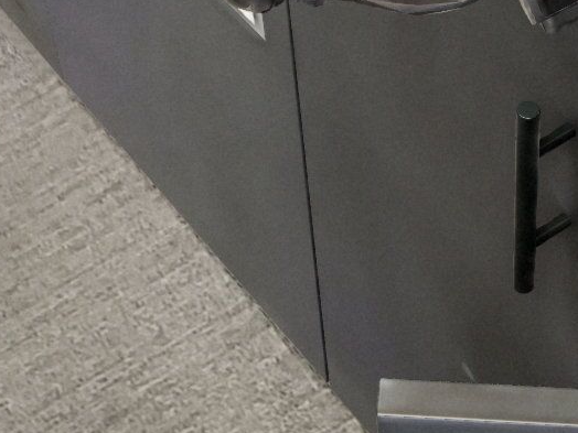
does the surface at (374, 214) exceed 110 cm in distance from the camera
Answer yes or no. Yes
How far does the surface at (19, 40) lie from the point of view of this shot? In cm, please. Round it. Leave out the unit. 208
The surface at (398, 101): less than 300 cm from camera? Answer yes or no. Yes
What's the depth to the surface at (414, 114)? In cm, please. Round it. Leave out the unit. 125
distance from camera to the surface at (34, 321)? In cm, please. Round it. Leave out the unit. 188
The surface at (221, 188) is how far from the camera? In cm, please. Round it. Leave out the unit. 167
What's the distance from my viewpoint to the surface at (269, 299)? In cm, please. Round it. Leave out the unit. 171
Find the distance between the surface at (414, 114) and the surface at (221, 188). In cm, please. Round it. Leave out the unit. 43
